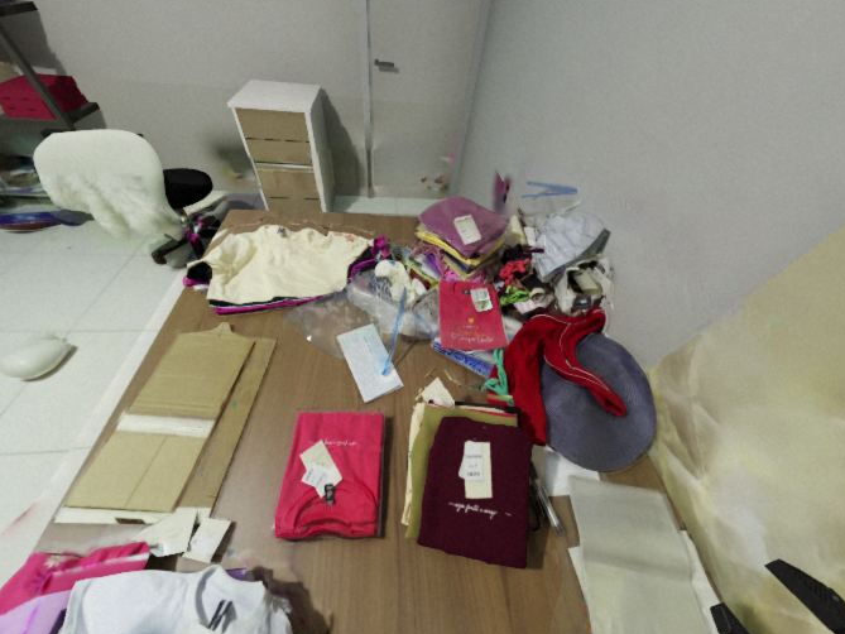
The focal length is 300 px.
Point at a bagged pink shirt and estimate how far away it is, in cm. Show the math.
Location: (323, 489)
Edge pixels: (283, 472), (382, 476)
Span in pixels = √((382 - 283)² + (476 - 472)²) = 99 px
Actual span ≈ 19.8 cm
Depth = focal length × actual span / span in pixels = 300 × 19.8 / 99 = 60.0 cm
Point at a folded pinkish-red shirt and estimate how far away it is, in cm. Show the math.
Location: (466, 321)
Edge pixels: (439, 316), (501, 313)
Span in pixels = √((501 - 439)² + (316 - 313)²) = 62 px
Actual span ≈ 18.9 cm
Depth = focal length × actual span / span in pixels = 300 × 18.9 / 62 = 91.5 cm
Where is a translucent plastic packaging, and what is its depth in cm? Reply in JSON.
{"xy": [624, 580], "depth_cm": 55.1}
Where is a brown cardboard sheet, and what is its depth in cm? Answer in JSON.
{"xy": [244, 388], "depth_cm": 72.3}
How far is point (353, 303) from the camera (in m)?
0.87
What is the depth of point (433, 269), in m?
0.95
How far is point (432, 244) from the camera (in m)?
0.98
